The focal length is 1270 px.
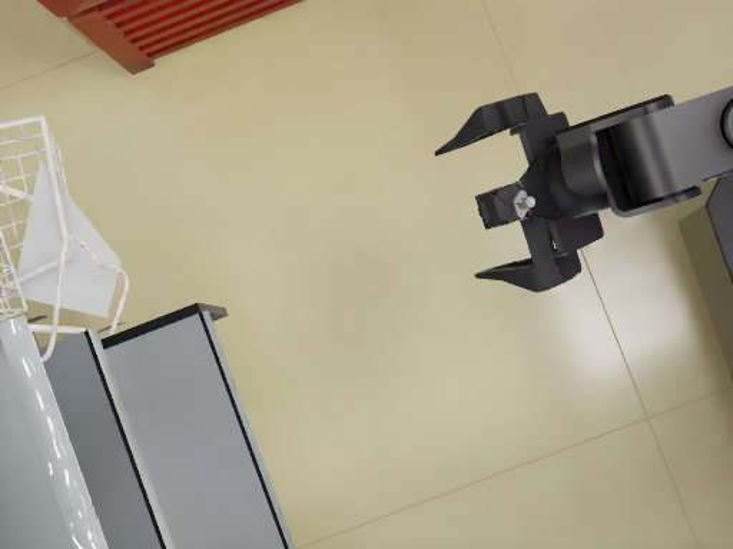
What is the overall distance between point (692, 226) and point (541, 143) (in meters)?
0.820

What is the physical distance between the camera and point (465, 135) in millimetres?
964

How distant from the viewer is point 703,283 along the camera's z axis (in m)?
1.746

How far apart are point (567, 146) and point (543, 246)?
79 millimetres

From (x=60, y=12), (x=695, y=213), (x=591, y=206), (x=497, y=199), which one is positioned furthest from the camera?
(x=695, y=213)

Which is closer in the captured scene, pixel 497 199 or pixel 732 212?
pixel 497 199

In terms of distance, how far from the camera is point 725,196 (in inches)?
62.14

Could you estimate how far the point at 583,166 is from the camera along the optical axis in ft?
2.952

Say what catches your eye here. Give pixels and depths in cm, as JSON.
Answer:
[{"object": "white wire basket", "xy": [88, 250], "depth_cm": 132.3}]

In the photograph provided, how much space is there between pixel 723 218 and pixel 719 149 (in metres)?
0.732

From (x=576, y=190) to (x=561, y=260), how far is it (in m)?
0.077

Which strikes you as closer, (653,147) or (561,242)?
(653,147)

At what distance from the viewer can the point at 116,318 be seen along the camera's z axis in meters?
1.404

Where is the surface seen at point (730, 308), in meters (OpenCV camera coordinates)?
(0.468, 0.043, 1.628)

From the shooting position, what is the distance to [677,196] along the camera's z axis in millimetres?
882

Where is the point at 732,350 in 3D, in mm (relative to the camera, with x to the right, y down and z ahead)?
(492, 103, 1705)

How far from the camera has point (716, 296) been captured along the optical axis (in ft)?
5.547

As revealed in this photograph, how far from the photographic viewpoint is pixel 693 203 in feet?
5.587
